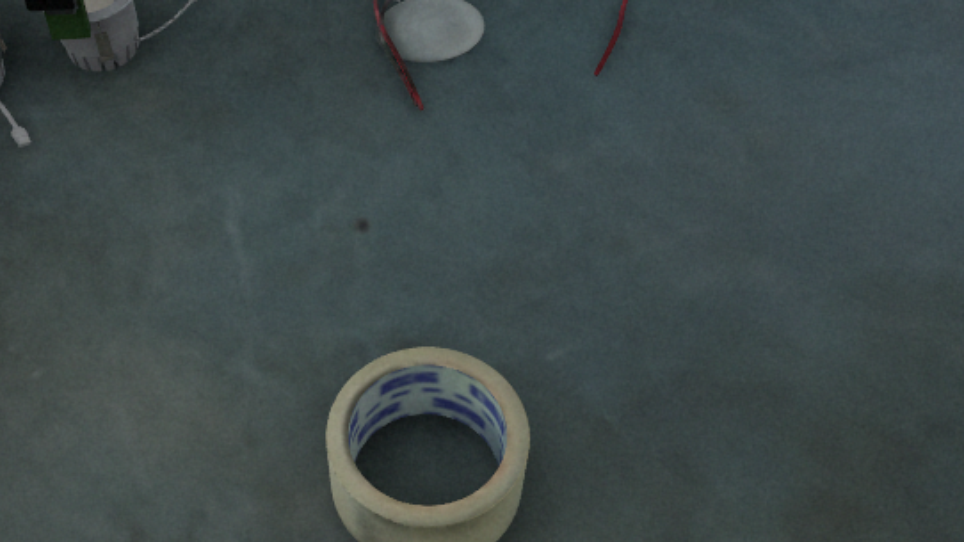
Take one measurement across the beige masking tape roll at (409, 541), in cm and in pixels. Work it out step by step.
True size: about 9.6 cm
Edges: (327, 457), (527, 457)
Size in pixels = 527 - 327 = 200 px
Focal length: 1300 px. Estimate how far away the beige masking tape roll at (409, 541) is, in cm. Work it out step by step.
Depth = focal length * true size / size in pixels = 1300 * 9.6 / 200 = 62.4 cm
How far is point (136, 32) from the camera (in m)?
0.83
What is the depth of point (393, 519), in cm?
60.8
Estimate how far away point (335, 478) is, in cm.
62.8
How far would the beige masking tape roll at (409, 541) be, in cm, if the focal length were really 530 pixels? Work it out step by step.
Depth = focal length * true size / size in pixels = 530 * 9.6 / 200 = 25.4 cm
